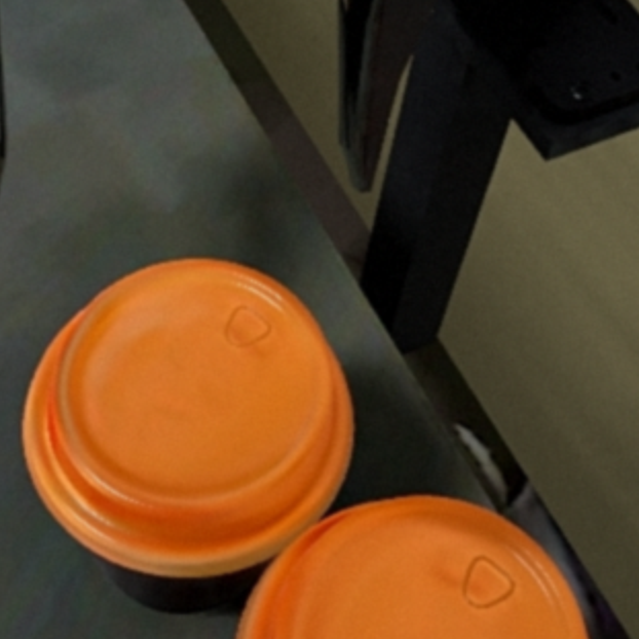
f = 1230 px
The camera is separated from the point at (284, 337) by 13.1in.
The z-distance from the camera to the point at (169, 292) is 13.3in.
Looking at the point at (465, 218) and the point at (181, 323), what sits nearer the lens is the point at (181, 323).
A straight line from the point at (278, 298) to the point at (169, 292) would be 1.2in long.
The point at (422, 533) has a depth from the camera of 12.1in.
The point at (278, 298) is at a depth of 13.2in.
